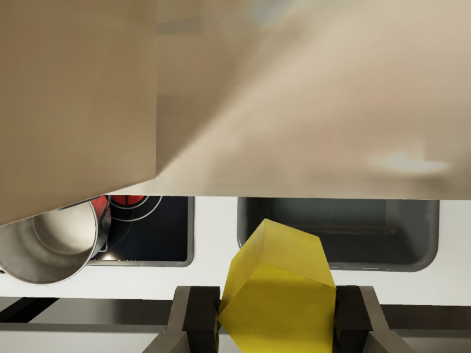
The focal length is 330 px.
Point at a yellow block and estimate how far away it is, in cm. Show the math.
Location: (289, 325)
Edges: (222, 293), (335, 300)
Span in the image = sqrt((335 - 222)^2 + (300 - 293)^2) = 113 px
Physical span: about 3.9 cm
Distance from the camera = focal length * physical span / span in the image = 330 * 3.9 / 113 = 11.4 cm
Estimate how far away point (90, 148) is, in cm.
8.0
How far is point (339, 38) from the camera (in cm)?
13.1
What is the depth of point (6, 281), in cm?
40.1
